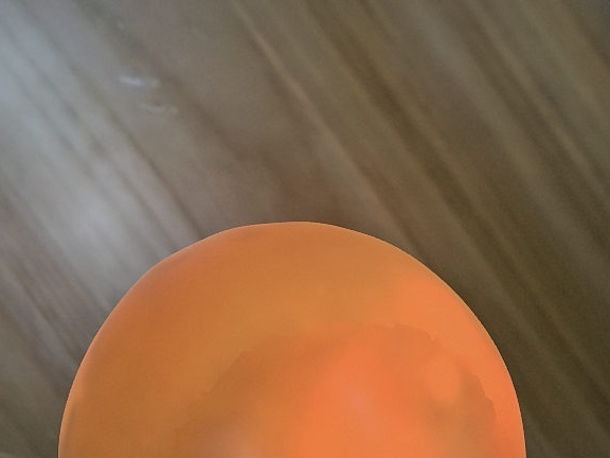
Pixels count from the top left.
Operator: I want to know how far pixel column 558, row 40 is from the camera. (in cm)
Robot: 15.9cm
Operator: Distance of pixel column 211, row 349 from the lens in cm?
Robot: 9.4cm
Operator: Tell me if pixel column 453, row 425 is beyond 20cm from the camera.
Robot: no
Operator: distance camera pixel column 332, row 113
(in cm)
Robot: 15.9cm
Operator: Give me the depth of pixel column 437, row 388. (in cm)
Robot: 9.5cm
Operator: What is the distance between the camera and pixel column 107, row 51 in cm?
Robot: 15.6cm
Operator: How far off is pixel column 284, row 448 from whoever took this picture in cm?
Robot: 8.7cm
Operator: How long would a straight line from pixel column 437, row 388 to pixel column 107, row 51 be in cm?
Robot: 10.6cm
